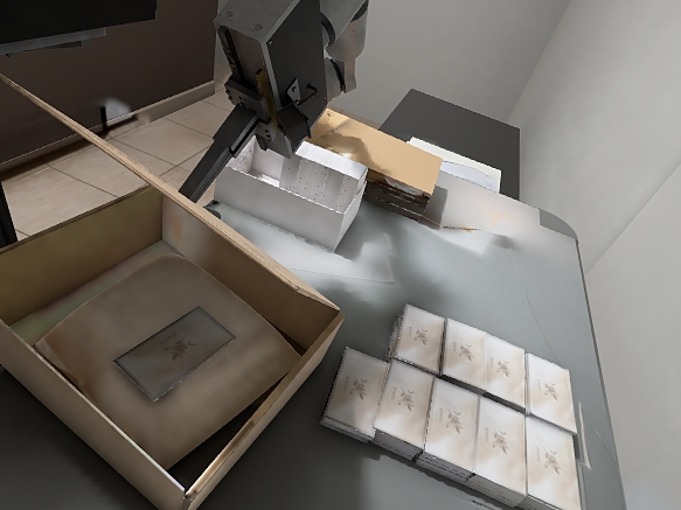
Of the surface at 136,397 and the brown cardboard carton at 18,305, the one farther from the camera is the brown cardboard carton at 18,305.
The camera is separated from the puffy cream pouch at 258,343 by 0.41 m.
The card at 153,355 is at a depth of 0.36 m.
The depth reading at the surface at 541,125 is 1.90 m.
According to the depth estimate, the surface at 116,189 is 2.06 m from the camera.
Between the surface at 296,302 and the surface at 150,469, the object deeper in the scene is the surface at 296,302.
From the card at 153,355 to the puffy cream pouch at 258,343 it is 0.09 m.
